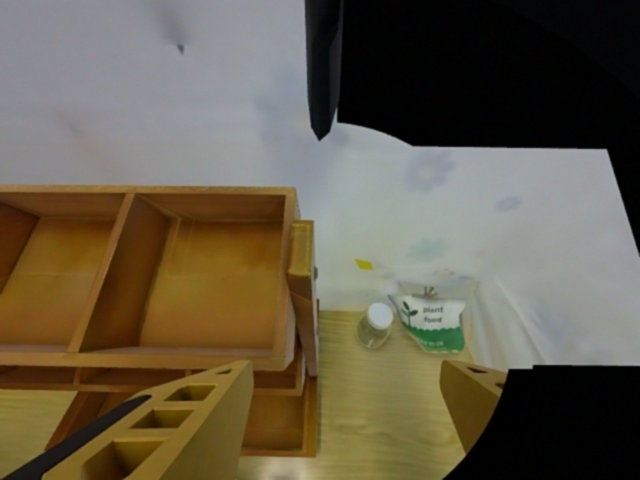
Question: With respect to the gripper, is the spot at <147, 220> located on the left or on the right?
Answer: left

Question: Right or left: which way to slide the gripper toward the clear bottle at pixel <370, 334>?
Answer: right

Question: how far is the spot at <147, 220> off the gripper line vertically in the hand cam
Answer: 4.6 centimetres up

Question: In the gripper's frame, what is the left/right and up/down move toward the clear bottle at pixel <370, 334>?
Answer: 8.4 centimetres right / 19.6 centimetres down

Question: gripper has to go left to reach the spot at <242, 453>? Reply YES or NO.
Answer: YES

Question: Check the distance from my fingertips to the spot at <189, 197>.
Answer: 16.9 centimetres

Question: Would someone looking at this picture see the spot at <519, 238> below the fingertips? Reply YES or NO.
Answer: NO

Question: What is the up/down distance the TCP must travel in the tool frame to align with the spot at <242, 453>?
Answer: 31.7 centimetres down

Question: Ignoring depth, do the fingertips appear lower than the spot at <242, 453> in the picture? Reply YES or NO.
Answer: NO

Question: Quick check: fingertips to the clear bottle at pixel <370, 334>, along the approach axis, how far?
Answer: 29.2 centimetres

